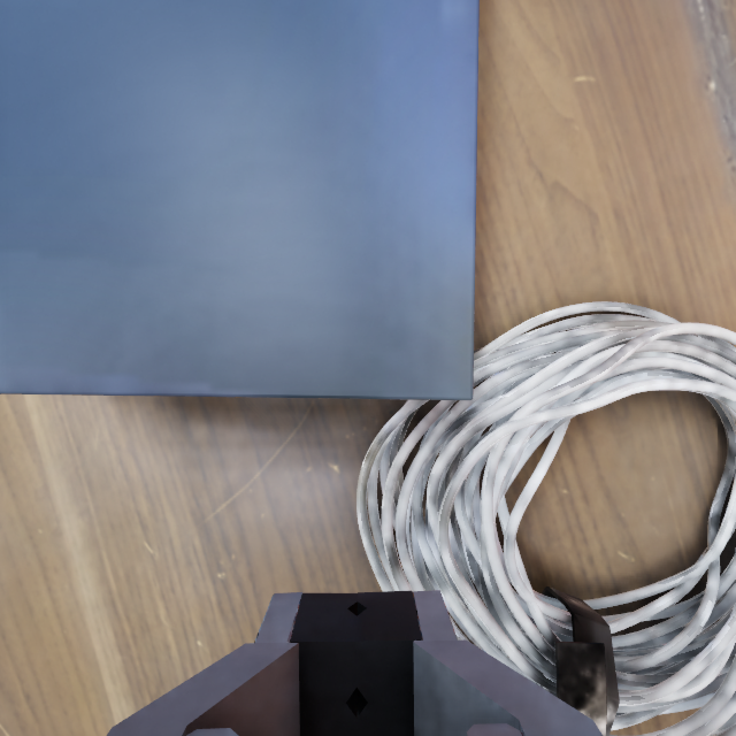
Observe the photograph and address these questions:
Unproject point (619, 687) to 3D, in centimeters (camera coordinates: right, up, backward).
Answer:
(10.1, -12.8, -19.0)

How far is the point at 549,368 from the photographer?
17.6 centimetres

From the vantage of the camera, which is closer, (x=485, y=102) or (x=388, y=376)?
(x=388, y=376)

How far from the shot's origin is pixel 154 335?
0.134 metres

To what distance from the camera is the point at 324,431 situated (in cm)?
22.2

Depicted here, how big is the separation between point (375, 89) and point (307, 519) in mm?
177

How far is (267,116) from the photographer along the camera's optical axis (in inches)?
5.20

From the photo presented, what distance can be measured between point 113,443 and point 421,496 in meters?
0.145

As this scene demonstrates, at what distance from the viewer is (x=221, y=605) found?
0.222 metres

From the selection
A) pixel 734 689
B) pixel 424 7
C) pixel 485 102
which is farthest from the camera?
pixel 485 102

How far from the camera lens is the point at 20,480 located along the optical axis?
0.723ft

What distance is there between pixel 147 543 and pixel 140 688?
0.069 metres

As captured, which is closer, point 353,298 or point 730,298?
point 353,298

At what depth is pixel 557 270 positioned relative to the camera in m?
0.222

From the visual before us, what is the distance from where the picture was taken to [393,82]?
0.131 m

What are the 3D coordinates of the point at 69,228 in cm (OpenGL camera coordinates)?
(-8.5, 4.0, -13.4)
